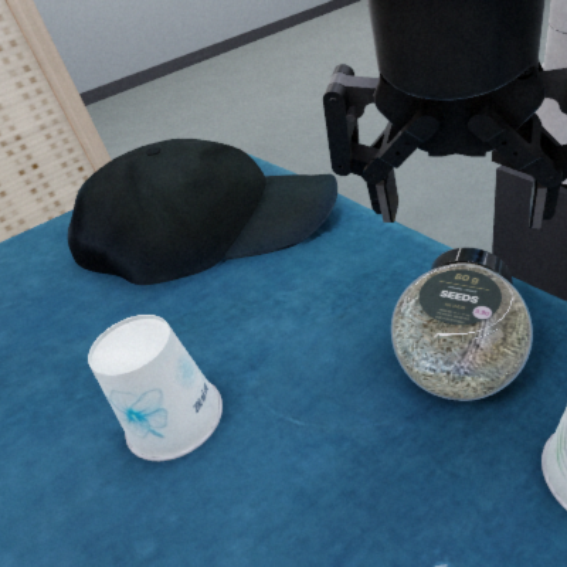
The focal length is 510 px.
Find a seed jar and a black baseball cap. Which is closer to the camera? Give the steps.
Seed jar: at (462, 349), depth ≈ 31.8 cm
Black baseball cap: at (165, 192), depth ≈ 49.0 cm
Compare the depths: 31.8 < 49.0
Closer to the camera: seed jar
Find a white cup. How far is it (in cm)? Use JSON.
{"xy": [129, 365], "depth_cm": 32.0}
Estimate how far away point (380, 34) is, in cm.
21.8
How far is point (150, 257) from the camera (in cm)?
49.6
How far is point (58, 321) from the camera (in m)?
0.49
